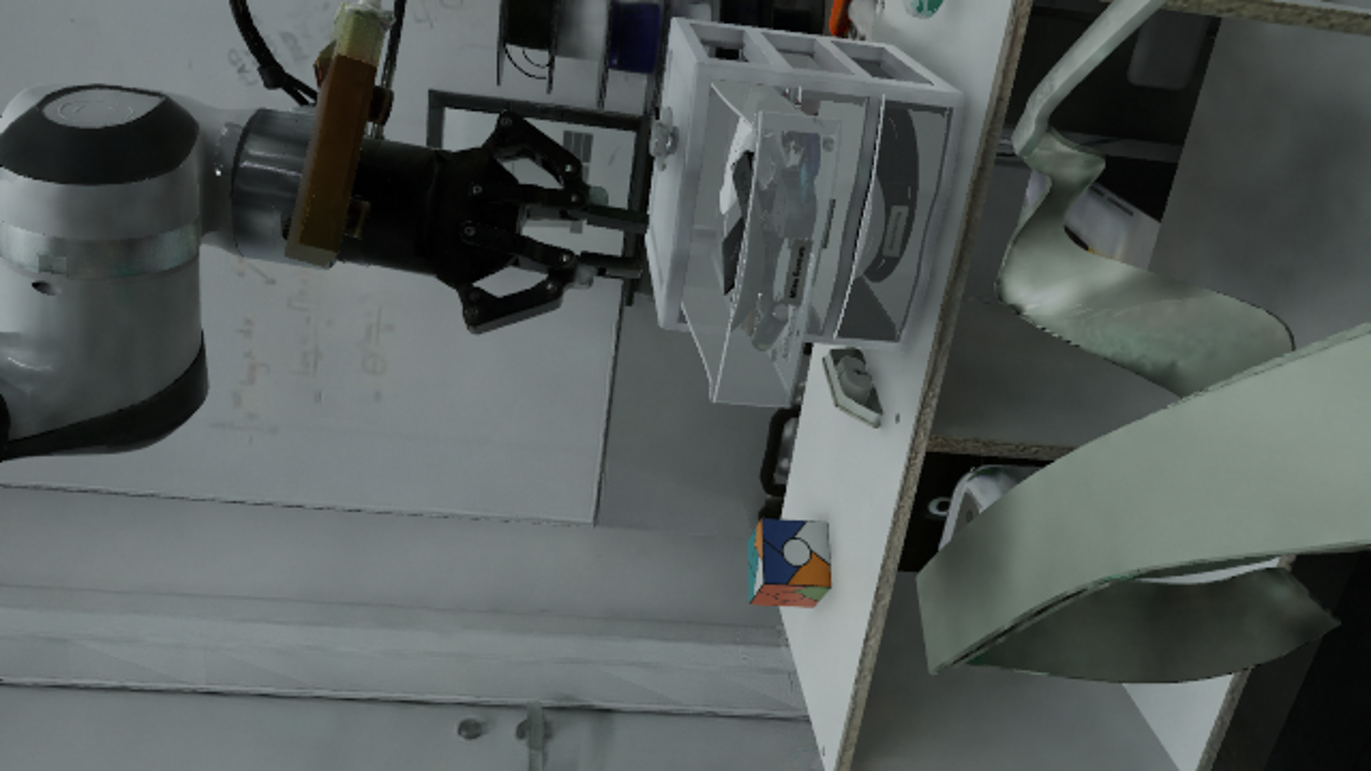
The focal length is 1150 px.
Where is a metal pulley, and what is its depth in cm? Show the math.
Location: (667, 135)
Edges: (659, 170), (668, 107)
Apparent size = √((668 - 659)² + (170 - 107)²) = 64 px
Real size ≈ 4.2 cm
Depth = focal length · real size / apparent size = 1150 · 4.2 / 64 = 75.5 cm
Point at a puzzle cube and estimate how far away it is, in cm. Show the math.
Location: (791, 547)
Edges: (789, 520), (789, 606)
Apparent size = 606 - 520 = 86 px
Real size ≈ 7.4 cm
Depth = focal length · real size / apparent size = 1150 · 7.4 / 86 = 99.0 cm
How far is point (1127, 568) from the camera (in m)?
0.232
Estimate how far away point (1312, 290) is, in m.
0.837
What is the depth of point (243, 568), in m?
1.880
